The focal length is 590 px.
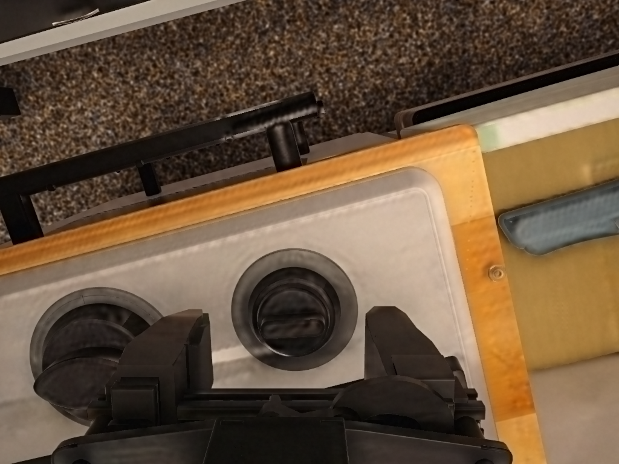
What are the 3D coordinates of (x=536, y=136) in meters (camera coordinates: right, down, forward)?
(0.093, -0.039, 0.242)

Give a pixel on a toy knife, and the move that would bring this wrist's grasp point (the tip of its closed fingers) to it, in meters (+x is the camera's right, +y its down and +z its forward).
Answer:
(555, 228), offset (0.141, -0.040, 0.127)

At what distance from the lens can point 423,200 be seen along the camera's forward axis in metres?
0.224

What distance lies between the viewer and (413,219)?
225mm

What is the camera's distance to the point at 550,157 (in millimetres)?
329

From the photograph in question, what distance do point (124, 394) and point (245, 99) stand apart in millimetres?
639

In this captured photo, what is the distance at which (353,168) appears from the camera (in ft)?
0.766

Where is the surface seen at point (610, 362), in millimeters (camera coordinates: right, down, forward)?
(174, 75, 342)

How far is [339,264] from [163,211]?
0.074 m

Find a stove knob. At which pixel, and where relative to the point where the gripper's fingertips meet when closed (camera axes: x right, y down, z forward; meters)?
(300, 296), offset (0.004, -0.014, 0.019)

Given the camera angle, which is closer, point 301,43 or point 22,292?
point 22,292

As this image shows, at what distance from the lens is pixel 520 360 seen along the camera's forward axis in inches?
9.76

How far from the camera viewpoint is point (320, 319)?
0.210 metres

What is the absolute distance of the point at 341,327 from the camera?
23.1 cm

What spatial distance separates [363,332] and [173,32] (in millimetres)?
606

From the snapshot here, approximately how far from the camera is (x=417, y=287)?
0.755 ft

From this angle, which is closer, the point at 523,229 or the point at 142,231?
the point at 142,231

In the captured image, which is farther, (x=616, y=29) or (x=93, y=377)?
(x=616, y=29)
